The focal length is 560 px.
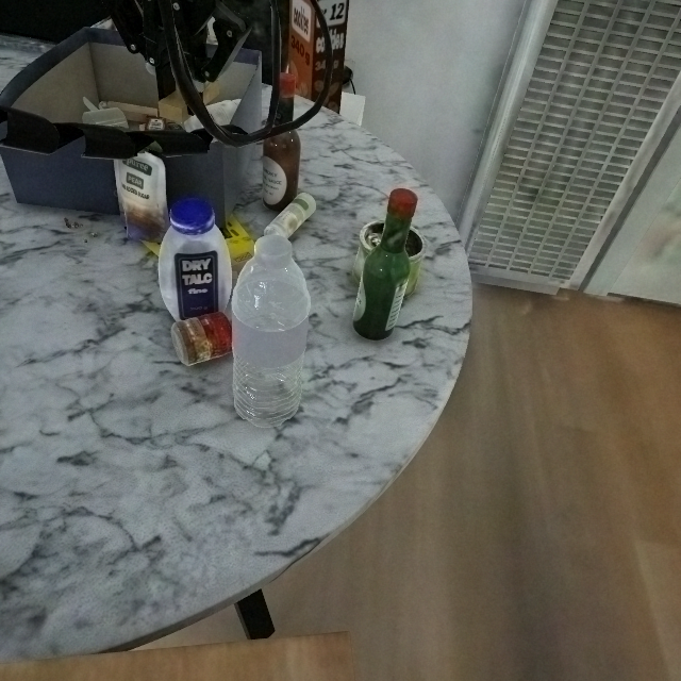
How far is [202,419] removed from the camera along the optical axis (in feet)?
1.745

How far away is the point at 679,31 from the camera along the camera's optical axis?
1.226m

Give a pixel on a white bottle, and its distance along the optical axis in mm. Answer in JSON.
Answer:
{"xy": [209, 284], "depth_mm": 574}

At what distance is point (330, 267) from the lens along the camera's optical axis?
711mm

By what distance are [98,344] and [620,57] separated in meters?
1.304

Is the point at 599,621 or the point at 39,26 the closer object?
the point at 599,621

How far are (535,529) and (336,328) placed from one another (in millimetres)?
941

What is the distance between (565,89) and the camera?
1348 mm

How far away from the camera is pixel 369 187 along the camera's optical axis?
85.4 cm

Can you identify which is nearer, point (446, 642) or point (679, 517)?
point (446, 642)

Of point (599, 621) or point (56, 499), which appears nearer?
point (56, 499)

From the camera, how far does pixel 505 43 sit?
1432mm

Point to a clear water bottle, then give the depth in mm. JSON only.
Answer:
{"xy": [271, 305], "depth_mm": 421}

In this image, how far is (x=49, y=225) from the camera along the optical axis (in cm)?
70.1

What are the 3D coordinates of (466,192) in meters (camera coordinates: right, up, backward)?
(0.390, 0.460, -1.731)

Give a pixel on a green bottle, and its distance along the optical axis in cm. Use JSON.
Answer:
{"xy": [387, 267], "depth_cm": 55.7}

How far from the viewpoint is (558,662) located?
1.122 m

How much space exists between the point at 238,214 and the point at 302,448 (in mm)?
380

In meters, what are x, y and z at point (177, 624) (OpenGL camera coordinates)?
(-0.120, -0.209, -0.412)

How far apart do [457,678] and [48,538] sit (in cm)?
93.0

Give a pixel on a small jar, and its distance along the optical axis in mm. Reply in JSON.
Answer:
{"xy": [203, 345], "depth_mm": 550}

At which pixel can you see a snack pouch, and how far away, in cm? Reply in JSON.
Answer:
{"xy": [149, 220], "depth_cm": 67.3}
